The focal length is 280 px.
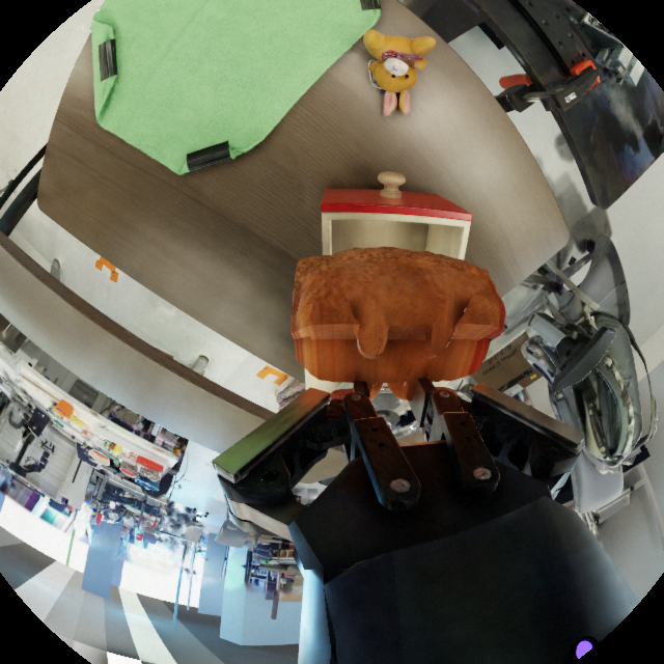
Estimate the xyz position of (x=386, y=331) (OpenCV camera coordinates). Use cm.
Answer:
(2.1, 0.0, 10.8)

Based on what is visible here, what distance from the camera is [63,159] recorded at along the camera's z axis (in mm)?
194

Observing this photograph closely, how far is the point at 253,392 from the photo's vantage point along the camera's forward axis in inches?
65.58

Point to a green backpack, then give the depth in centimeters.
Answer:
[614, 389], 48.5 centimeters

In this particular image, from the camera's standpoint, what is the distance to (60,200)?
0.230 metres

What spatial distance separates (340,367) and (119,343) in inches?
8.99

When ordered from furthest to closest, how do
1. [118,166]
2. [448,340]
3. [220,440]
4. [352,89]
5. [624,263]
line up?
[624,263] > [220,440] > [118,166] > [352,89] > [448,340]

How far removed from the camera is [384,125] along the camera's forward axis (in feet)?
0.692

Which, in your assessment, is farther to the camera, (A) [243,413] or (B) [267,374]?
(B) [267,374]

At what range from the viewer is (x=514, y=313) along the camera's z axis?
4.036 feet

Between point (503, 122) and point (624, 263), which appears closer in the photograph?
point (503, 122)

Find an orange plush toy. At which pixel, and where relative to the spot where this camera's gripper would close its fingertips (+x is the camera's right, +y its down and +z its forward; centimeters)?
(410,51), offset (3.2, -25.7, -2.6)

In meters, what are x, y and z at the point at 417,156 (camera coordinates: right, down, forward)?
(0.083, -0.171, 0.229)

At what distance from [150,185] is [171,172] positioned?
32 millimetres

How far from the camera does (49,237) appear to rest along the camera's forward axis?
0.907 meters

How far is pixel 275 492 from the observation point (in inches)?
2.78

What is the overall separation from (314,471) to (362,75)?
0.495 m

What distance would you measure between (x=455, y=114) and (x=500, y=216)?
124mm

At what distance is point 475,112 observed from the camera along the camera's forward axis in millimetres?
191
